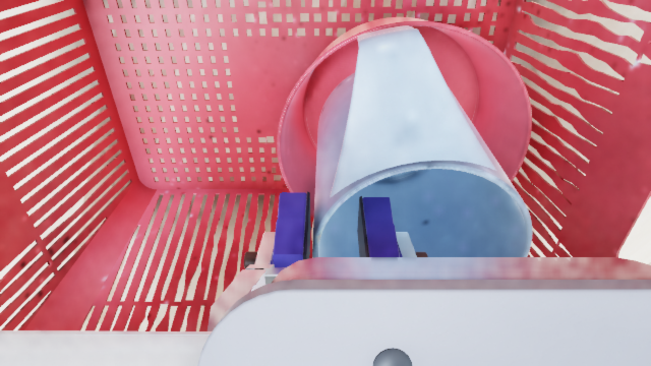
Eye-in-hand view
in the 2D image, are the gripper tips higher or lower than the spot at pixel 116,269 higher
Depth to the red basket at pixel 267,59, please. roughly 22.2 cm
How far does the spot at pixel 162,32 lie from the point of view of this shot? roughly 21.4 cm
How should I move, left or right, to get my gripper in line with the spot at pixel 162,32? left
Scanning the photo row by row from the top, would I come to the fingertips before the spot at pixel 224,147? no
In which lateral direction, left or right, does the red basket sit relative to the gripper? left
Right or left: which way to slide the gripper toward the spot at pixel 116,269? left
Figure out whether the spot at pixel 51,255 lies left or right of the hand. left
